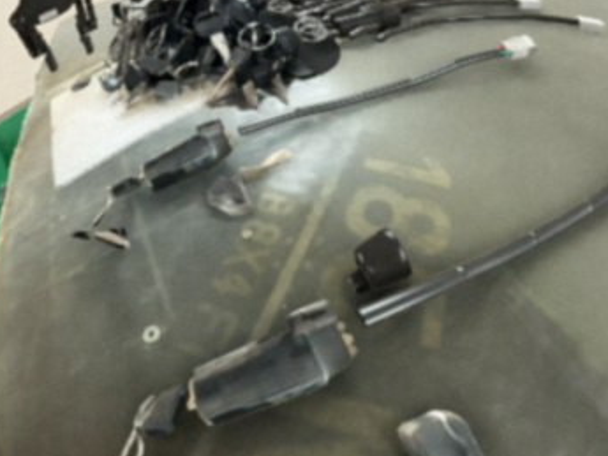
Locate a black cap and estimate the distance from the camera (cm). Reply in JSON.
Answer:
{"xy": [372, 263], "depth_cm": 12.5}

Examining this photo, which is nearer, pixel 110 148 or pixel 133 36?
pixel 110 148

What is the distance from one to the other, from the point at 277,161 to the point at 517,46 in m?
0.18

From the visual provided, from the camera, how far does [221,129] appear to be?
0.20m

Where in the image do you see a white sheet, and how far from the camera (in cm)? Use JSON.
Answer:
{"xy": [78, 113], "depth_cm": 31.2}

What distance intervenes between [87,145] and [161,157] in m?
0.12

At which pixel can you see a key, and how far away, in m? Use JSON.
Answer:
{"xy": [441, 433], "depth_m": 0.093}

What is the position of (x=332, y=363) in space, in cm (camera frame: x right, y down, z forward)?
(0.8, 3.8, 10.7)

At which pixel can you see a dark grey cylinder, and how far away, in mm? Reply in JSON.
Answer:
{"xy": [254, 365], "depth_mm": 106}

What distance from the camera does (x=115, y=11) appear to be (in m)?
0.33

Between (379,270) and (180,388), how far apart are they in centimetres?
7.5

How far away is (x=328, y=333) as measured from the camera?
0.11m

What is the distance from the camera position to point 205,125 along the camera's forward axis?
0.650ft

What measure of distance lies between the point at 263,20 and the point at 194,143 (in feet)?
0.66

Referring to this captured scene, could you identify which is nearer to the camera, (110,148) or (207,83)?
(110,148)

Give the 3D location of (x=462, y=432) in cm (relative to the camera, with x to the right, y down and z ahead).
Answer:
(4.4, 5.7, 9.3)

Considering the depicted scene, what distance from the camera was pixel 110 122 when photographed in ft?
0.91

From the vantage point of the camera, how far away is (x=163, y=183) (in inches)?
7.58

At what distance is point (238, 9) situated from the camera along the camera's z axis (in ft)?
0.82

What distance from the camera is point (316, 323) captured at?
0.364ft

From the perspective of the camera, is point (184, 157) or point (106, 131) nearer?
point (184, 157)
